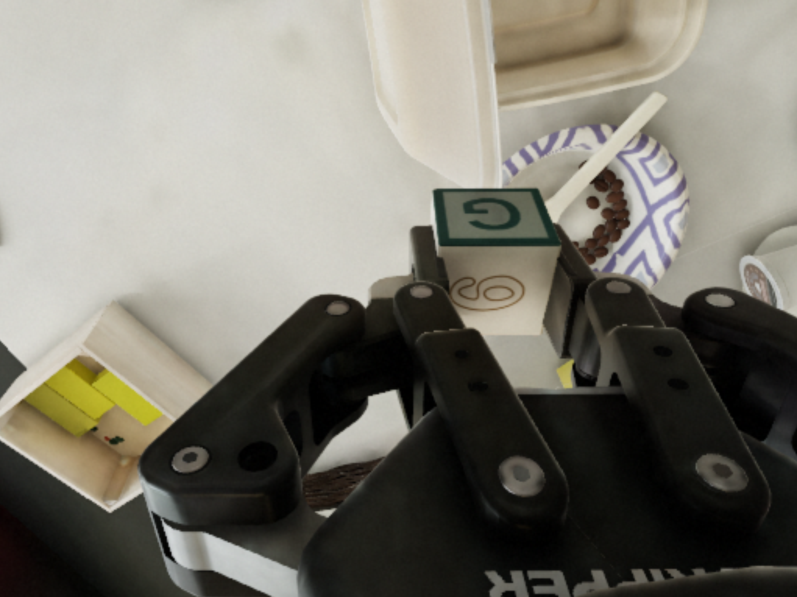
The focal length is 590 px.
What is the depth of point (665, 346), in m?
0.10
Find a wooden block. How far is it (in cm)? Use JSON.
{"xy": [499, 250], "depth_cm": 14.4}
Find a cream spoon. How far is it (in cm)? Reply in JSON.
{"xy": [630, 131], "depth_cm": 35.6}
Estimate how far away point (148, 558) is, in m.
1.07
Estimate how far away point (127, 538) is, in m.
1.04
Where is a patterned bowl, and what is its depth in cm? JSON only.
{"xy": [652, 211], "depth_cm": 40.9}
